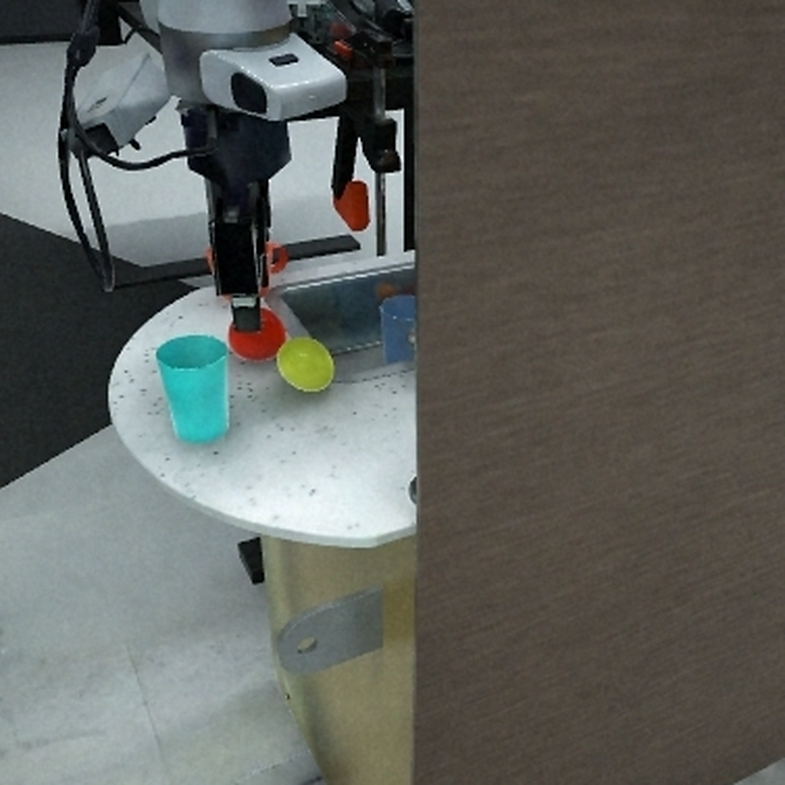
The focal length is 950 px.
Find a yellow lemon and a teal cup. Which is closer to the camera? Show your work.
Yellow lemon: at (305, 367), depth ≈ 72.4 cm
Teal cup: at (182, 377), depth ≈ 65.2 cm
Compare the depths: 65.2 < 72.4
Closer: teal cup
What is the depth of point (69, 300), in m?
2.022
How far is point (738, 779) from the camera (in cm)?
113.3
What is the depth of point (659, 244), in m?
0.593
